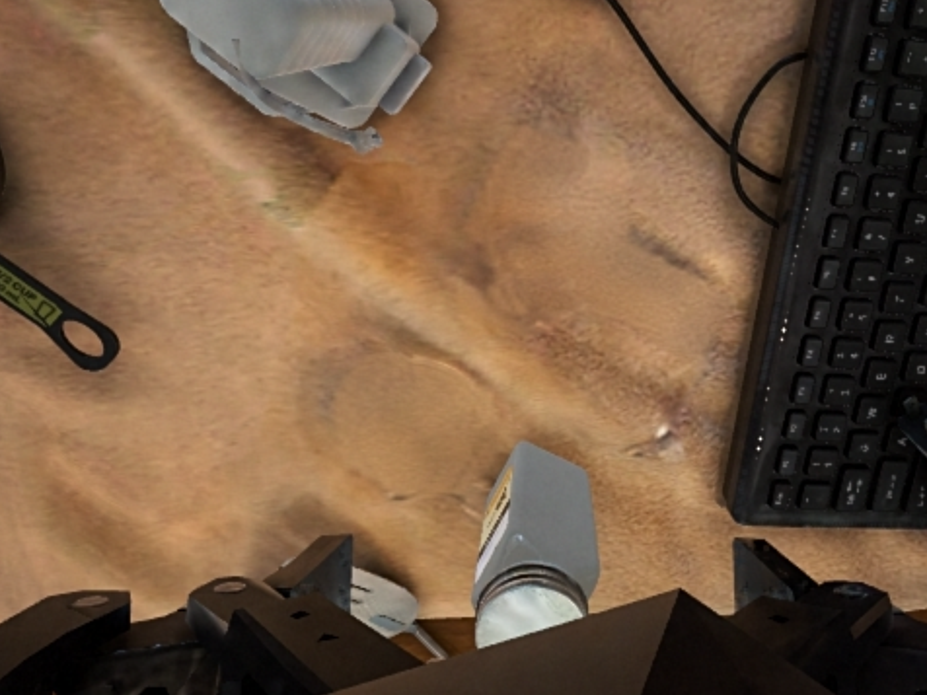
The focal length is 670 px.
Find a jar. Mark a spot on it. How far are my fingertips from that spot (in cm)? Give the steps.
Where the fingertips would meet: pixel (540, 567), depth ≈ 16.2 cm
Jar: pixel (540, 509), depth ≈ 29.2 cm
Ahead = object depth − fingertip depth = 29.2 − 16.2 = 13.0 cm
Right of the fingertips ≈ 0.0 cm
Down from the fingertips ≈ 3.4 cm
Distance = √(ahead² + right² + down²) = √(13.0² + 0.0² + 3.4²) = 13.4 cm
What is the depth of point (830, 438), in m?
0.32
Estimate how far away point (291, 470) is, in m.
0.35
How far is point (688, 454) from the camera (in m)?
0.34
